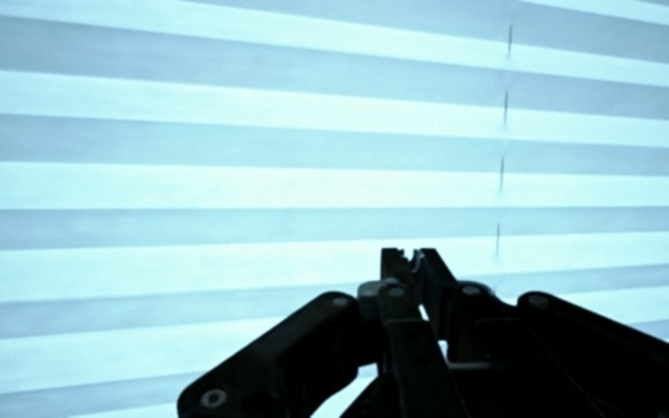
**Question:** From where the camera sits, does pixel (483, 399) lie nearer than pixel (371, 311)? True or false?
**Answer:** True.

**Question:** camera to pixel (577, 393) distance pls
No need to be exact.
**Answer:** Approximately 0.08 m.

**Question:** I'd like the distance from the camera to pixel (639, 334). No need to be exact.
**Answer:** Approximately 0.10 m.

